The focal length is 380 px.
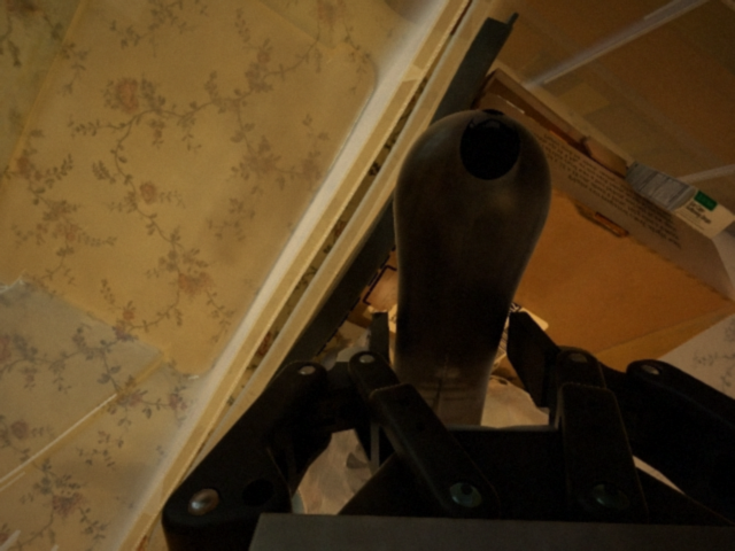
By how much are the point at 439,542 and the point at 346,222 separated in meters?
0.443

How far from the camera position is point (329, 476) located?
0.322m

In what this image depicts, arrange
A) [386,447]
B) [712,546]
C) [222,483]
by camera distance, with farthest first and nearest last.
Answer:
1. [386,447]
2. [222,483]
3. [712,546]

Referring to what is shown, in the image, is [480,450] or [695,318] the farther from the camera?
[695,318]

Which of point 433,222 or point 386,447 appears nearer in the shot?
point 386,447

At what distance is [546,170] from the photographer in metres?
0.114

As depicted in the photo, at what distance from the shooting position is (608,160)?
14.69 inches

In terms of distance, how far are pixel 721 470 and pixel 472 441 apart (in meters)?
0.063

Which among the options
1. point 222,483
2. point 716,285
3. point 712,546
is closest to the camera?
point 712,546

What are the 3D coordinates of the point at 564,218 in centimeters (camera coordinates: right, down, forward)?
(16.3, -4.7, 31.5)

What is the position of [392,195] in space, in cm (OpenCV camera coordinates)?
(2.0, -6.5, 31.2)

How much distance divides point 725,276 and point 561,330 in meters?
0.146

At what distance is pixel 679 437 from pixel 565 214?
238 mm

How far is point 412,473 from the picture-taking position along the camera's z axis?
75mm

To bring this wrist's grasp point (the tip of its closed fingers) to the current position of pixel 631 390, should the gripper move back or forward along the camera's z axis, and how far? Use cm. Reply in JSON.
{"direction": "back", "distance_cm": 5.8}

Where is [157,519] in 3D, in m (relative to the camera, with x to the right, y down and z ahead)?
(-0.298, 0.347, 0.541)

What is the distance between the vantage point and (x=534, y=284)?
0.351m

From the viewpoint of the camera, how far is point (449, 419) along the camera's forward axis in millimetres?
171

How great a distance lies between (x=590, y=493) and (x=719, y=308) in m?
0.365

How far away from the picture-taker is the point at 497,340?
147 millimetres

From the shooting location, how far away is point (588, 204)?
311 mm

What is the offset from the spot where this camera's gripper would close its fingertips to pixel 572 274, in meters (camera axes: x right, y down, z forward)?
(0.147, -0.024, 0.170)

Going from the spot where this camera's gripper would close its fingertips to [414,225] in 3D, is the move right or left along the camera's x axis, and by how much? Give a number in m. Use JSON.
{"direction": "left", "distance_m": 0.019}

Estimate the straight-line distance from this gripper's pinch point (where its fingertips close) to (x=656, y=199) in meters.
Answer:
0.282

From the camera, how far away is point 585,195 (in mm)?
317
